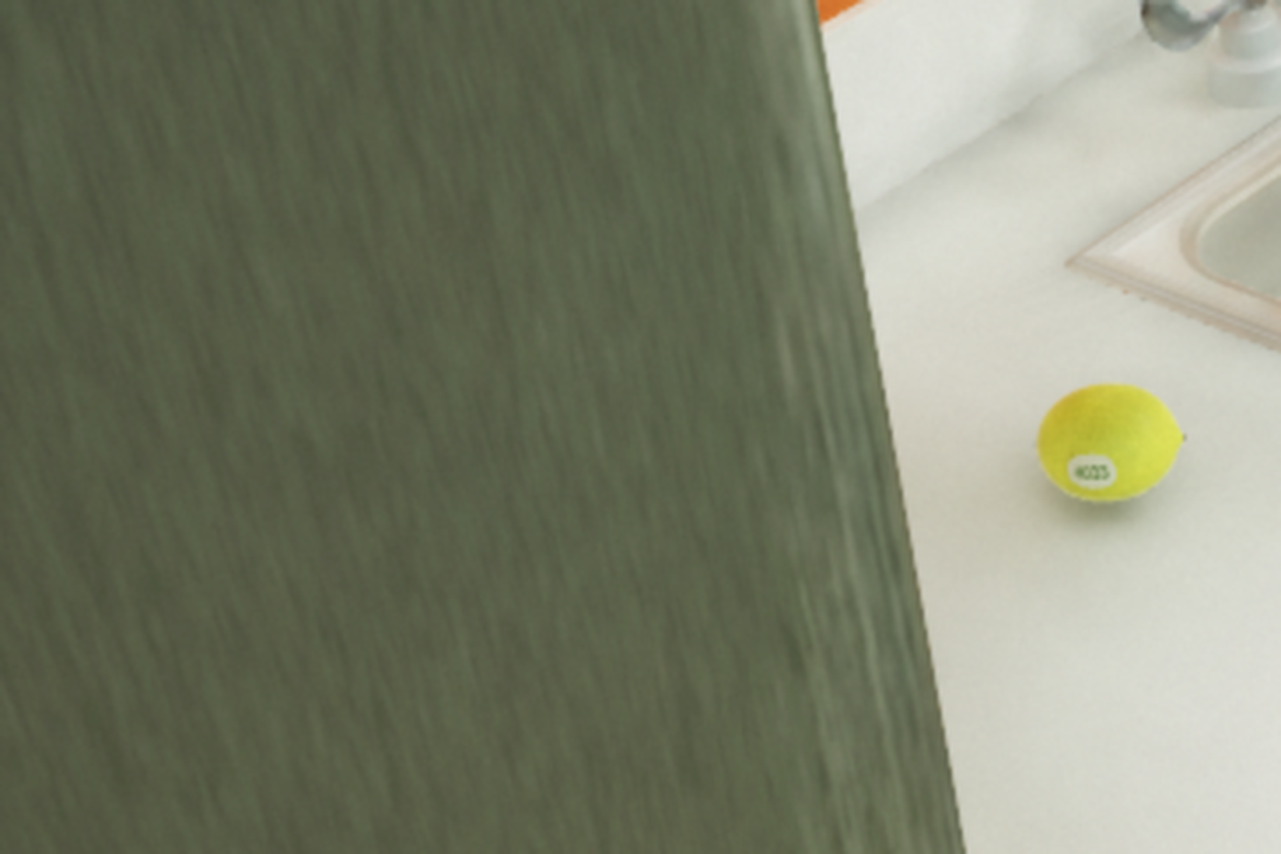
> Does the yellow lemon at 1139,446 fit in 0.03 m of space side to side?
No.
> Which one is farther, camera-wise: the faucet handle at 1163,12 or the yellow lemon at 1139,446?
faucet handle
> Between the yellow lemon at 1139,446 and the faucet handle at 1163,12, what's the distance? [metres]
0.31
